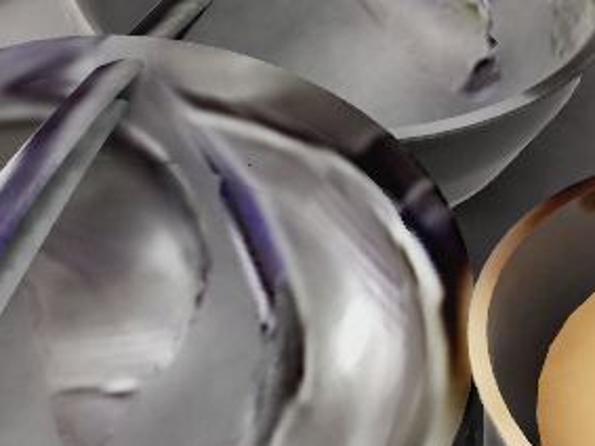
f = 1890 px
camera depth of the spot at <202, 297> ... 614 mm.
the spot at <543, 356> distance to camera ... 599 mm.
measured depth of the spot at <432, 133> ... 609 mm.
the spot at <499, 215> z distance from camera ... 706 mm.
